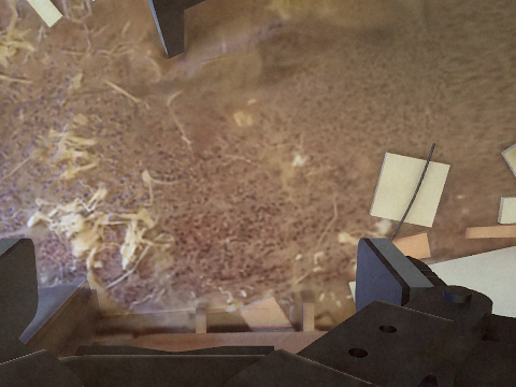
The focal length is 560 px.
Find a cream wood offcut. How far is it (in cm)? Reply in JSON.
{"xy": [390, 203], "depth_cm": 121.6}
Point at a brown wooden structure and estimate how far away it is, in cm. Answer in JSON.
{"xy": [85, 332], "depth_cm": 118.3}
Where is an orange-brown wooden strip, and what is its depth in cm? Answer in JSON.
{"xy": [484, 229], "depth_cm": 122.6}
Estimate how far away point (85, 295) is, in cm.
122.8
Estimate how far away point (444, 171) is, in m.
1.196
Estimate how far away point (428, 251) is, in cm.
123.8
